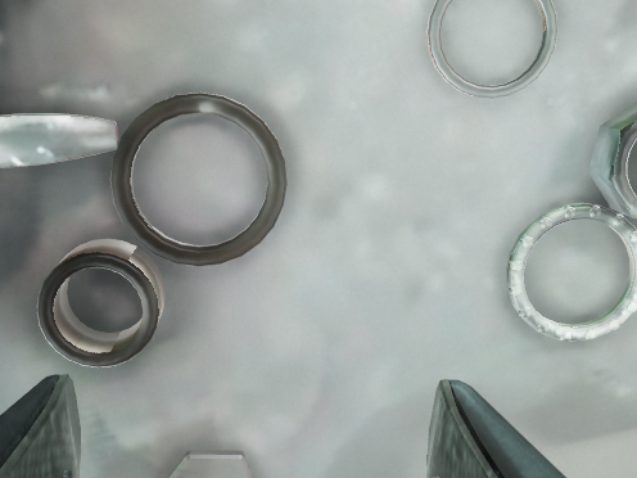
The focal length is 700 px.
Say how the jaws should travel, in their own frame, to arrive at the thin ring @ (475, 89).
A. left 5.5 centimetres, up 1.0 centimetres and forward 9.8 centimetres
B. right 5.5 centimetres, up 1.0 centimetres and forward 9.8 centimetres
B. right 5.5 centimetres, up 1.0 centimetres and forward 9.8 centimetres
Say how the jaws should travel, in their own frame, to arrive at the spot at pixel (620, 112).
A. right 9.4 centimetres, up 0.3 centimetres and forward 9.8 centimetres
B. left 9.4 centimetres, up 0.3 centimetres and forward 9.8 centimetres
A. right 9.4 centimetres, up 0.3 centimetres and forward 9.8 centimetres
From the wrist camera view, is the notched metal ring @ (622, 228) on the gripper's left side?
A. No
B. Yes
A. No
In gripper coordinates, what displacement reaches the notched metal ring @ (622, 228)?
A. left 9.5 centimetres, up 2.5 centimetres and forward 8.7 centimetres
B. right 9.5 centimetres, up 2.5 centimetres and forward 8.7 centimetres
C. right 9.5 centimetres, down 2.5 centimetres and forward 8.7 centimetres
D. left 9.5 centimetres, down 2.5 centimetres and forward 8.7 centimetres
C. right 9.5 centimetres, down 2.5 centimetres and forward 8.7 centimetres
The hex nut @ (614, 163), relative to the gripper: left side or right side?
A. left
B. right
B. right
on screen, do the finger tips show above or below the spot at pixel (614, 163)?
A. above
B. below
B. below
